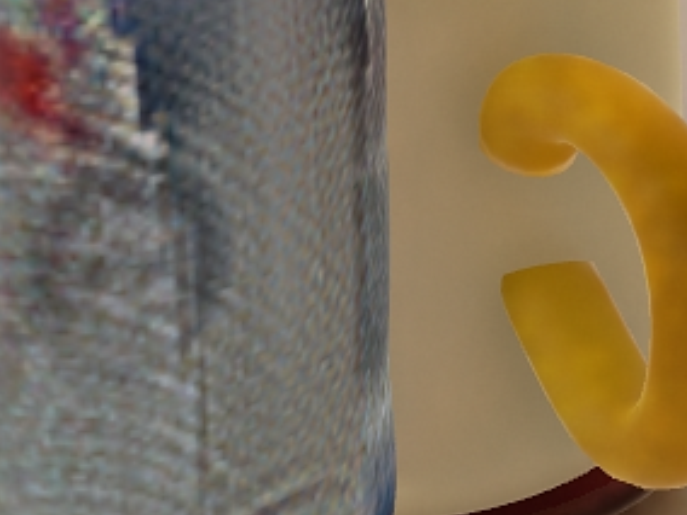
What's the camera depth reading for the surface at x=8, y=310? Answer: Roughly 47.3 centimeters
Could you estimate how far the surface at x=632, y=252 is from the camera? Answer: Roughly 61.5 centimeters
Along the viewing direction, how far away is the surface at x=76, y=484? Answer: Roughly 48.2 centimeters
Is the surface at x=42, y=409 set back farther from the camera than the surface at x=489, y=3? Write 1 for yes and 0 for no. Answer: 0
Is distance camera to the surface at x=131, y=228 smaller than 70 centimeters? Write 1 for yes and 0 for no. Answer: 1
